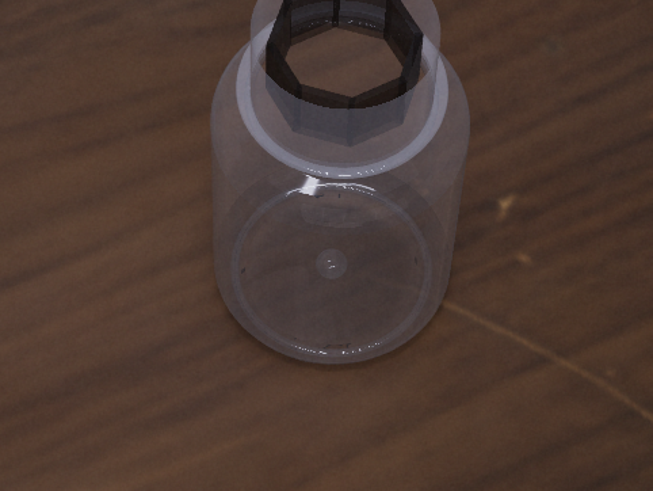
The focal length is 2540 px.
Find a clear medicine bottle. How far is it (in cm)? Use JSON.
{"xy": [335, 42], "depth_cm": 46.5}
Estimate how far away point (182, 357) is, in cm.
48.1
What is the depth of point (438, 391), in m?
0.477
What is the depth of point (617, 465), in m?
0.468
